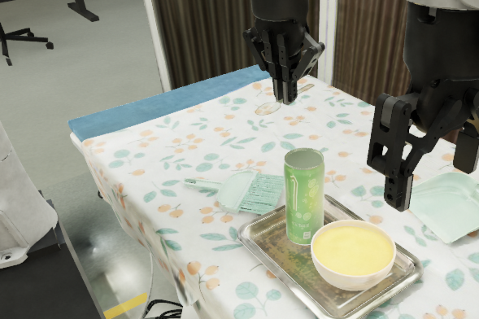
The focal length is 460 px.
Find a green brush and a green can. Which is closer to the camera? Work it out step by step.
Green brush: pixel (244, 182), depth: about 84.2 cm
Green can: pixel (306, 180), depth: about 62.9 cm
Compare the depths: 62.9 < 84.2
Closer to the camera: green can
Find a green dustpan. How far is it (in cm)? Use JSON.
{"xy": [455, 192], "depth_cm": 80.9}
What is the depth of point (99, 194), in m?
2.06
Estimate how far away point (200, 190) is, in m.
0.84
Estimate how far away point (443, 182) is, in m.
0.81
